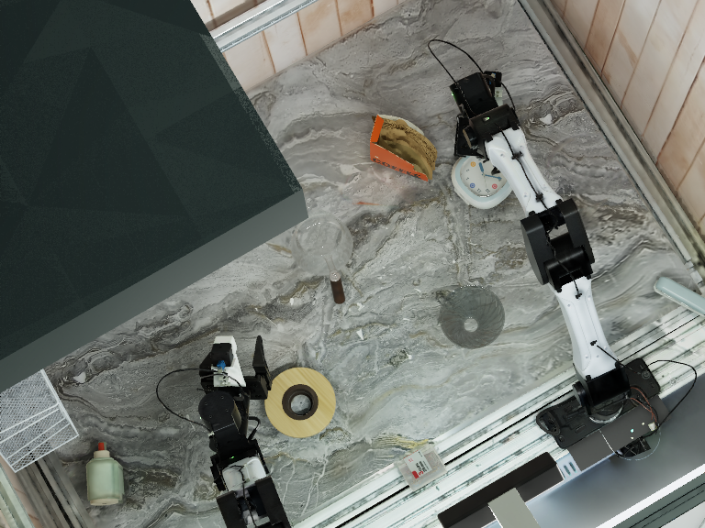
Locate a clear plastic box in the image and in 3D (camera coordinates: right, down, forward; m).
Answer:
(423, 461), at (0.120, 0.333, 3.654)

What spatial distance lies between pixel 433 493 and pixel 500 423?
171 millimetres

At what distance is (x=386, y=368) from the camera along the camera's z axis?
3703 millimetres

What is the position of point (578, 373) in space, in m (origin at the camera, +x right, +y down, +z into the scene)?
(0.371, 0.180, 3.561)

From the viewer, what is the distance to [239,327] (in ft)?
12.226

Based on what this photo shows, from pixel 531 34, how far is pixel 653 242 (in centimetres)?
42.9

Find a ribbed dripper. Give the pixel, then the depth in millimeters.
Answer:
(472, 305), 3677 millimeters

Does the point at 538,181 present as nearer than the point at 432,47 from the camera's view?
Yes

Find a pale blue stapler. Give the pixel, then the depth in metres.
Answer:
[671, 289], 3.678 metres

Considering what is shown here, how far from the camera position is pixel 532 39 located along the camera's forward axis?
150.50 inches

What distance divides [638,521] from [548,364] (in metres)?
1.029

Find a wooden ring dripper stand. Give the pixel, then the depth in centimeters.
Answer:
(319, 412), 366.2 centimeters

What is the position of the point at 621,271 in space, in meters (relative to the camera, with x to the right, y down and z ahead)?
(0.463, 0.013, 3.729)

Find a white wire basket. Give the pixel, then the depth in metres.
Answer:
(25, 385), 3.420 metres

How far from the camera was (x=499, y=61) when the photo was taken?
381.6 cm

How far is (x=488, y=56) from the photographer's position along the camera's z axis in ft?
12.528

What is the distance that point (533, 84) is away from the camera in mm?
3805

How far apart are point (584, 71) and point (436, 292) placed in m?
0.493

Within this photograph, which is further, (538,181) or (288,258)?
(288,258)

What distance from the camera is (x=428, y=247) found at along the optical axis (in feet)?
12.292

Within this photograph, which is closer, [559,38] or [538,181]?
[538,181]

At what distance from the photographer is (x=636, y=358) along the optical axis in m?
3.685
